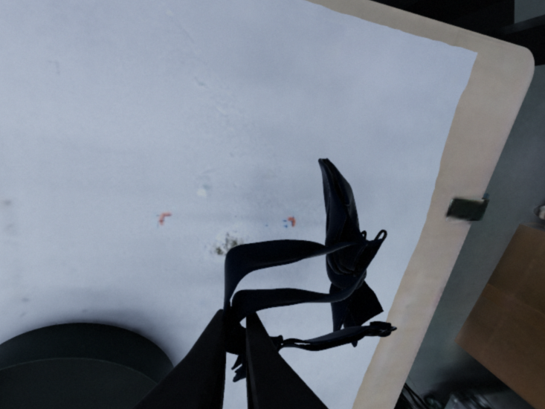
**How long would a straight line from the dark navy bow tie located at (349, 290) to the point at (498, 19) be in m? Just the number.**
0.899

**How long would a straight line from the point at (407, 359) to the point at (475, 187) be in m? Just the number.**
0.233

**How long would a straight line from the point at (26, 373) to the point at (108, 338) be in m? Just the number.**
0.071

**How long would a straight line from the point at (202, 390) to the point at (461, 111) be in m? Just the number.**
0.297

**From the camera's point of view, which is nearer: the dark navy bow tie located at (349, 290) or the point at (108, 338)?**
dark navy bow tie located at (349, 290)

**Estimate depth: the point at (461, 111). Answer in m. Just the number.**
0.251

